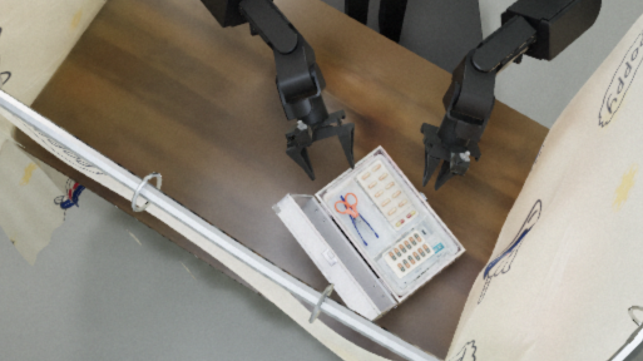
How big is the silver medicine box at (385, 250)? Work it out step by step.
Physical size ≈ 25.8 cm
Opposite edges: (332, 180), (416, 290)
Size in pixels = √((416 − 332)² + (290 − 180)²) = 138 px
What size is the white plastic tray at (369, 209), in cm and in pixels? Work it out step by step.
Physical size ≈ 23.8 cm
Opposite edges: (351, 174), (429, 274)
Size in pixels = √((429 − 351)² + (274 − 174)²) = 127 px
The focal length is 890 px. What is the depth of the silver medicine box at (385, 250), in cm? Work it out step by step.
Depth = focal length × physical size / size in pixels = 890 × 25.8 / 138 = 166.4 cm
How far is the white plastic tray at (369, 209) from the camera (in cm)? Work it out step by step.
Depth = focal length × physical size / size in pixels = 890 × 23.8 / 127 = 166.8 cm
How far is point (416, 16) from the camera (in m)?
2.435
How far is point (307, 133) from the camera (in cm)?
146.7
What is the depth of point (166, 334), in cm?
243.5
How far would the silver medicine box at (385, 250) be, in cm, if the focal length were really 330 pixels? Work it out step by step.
Depth = focal length × physical size / size in pixels = 330 × 25.8 / 138 = 61.7 cm
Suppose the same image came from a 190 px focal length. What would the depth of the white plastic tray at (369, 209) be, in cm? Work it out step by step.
Depth = focal length × physical size / size in pixels = 190 × 23.8 / 127 = 35.6 cm
